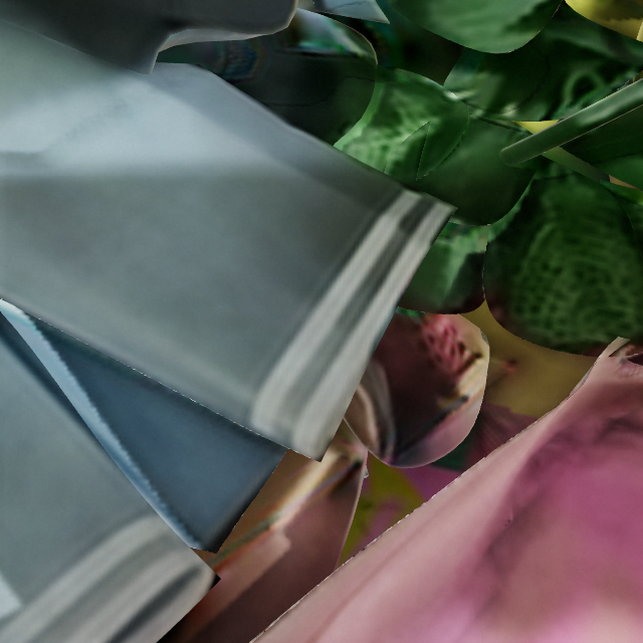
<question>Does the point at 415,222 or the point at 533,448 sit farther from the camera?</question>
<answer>The point at 533,448</answer>
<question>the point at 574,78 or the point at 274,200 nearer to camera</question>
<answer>The point at 274,200</answer>
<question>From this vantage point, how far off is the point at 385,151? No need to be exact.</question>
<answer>21 cm</answer>
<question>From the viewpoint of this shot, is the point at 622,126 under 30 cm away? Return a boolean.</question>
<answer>True</answer>
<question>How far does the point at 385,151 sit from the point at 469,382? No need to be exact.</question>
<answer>7 cm</answer>
